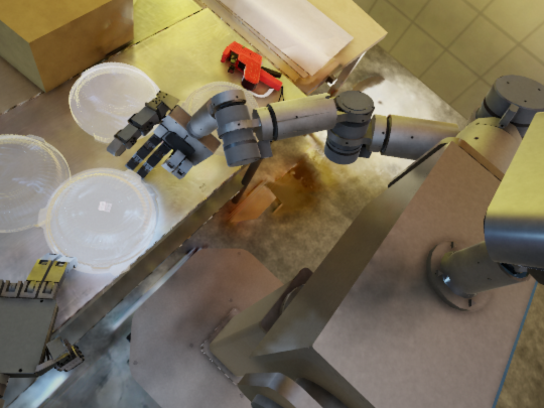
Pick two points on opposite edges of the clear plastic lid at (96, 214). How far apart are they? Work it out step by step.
Real size ≈ 24.1 cm
Edge pixels: (59, 185), (143, 251)
Size in the image = √((143 - 59)² + (251 - 185)²) = 107 px
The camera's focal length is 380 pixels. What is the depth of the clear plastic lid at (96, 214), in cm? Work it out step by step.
Depth = focal length · real size / size in the image = 380 · 24.1 / 107 = 85.6 cm
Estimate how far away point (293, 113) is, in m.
0.644
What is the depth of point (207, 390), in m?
1.192
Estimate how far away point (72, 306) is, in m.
0.808
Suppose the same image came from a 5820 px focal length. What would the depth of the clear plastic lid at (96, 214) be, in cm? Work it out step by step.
Depth = focal length · real size / size in the image = 5820 · 24.1 / 107 = 1310.9 cm
